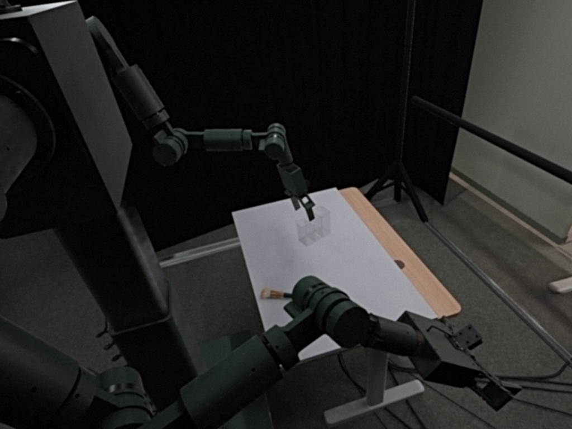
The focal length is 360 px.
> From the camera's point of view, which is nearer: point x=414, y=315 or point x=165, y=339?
Point x=414, y=315
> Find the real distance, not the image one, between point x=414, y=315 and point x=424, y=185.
231 centimetres
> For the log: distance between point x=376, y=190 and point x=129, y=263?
202 centimetres
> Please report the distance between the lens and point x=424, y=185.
267 centimetres
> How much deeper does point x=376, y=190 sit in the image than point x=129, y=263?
176 centimetres
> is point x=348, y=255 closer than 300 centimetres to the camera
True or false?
True
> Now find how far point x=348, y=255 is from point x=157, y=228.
150 centimetres
